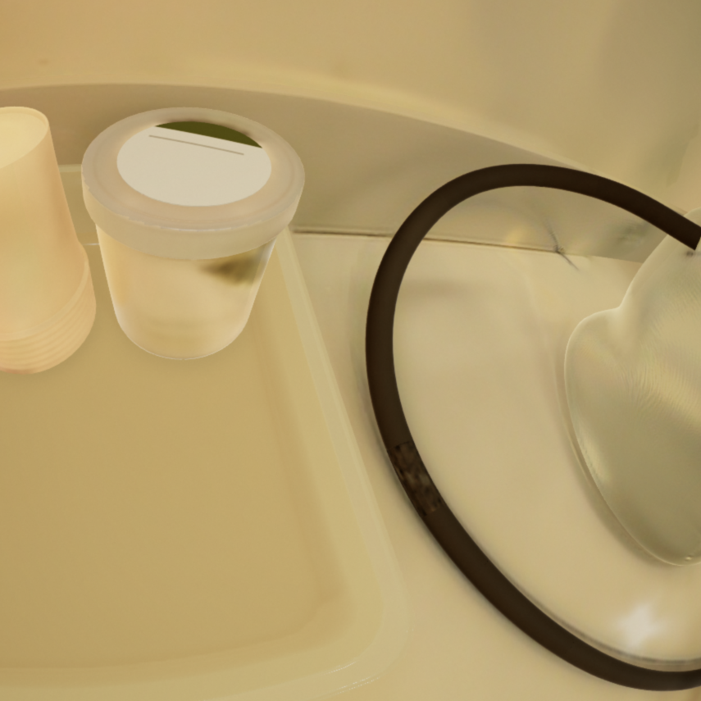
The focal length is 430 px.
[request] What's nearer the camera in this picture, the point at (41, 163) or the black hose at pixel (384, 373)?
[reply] The point at (41, 163).
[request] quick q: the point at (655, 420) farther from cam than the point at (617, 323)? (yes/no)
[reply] No.
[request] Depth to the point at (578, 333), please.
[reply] 30.0cm.
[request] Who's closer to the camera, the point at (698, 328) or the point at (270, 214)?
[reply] The point at (270, 214).
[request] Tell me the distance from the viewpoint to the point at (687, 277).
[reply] 18.6cm.
